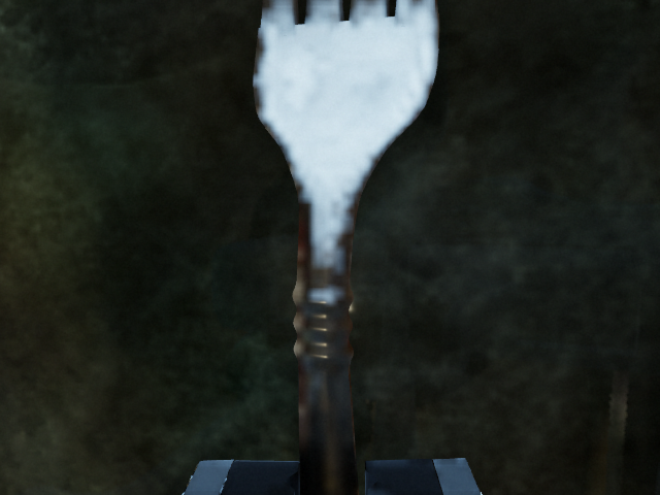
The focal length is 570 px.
How far from the camera would you say the fork seen at (323, 126) is, in millimeters?
74

What is the Euclidean distance between the point at (341, 205) and the fork seen at (323, 126), in millimeters?
11

Depth reading at the point at (321, 182), in millimeters?
73

